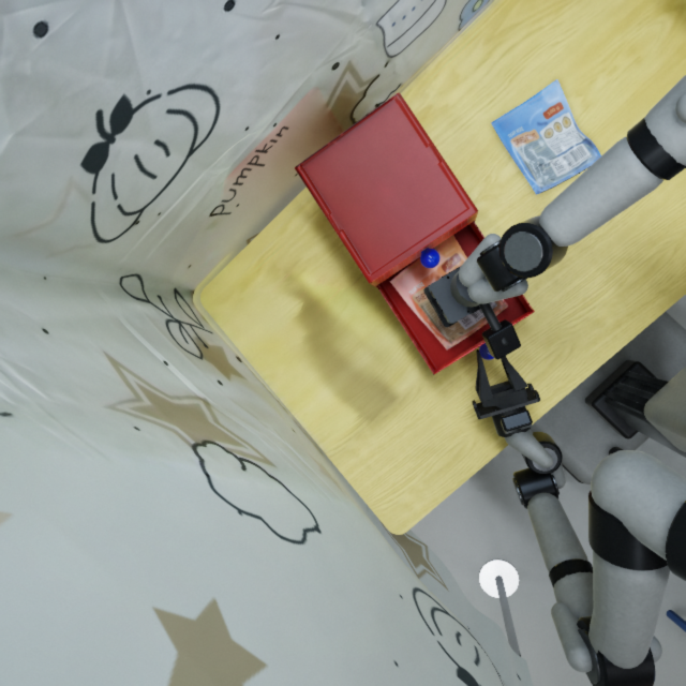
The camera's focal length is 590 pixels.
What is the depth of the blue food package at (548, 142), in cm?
105.4
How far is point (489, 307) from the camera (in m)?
0.82
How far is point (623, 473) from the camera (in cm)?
61.0
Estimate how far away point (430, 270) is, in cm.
100.0
